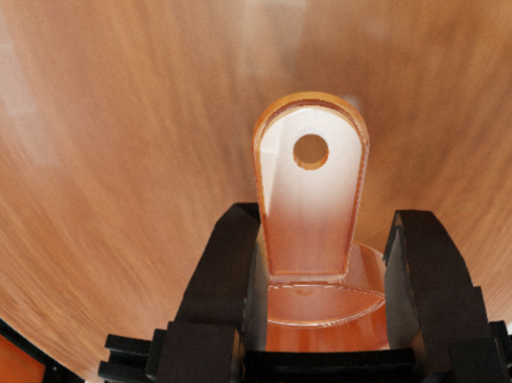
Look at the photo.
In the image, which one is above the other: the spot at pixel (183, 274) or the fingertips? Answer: the fingertips
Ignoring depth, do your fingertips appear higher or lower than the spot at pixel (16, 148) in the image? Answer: lower
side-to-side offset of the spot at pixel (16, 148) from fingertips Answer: 0.106m left
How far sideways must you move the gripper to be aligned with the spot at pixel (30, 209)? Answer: 0.119m left
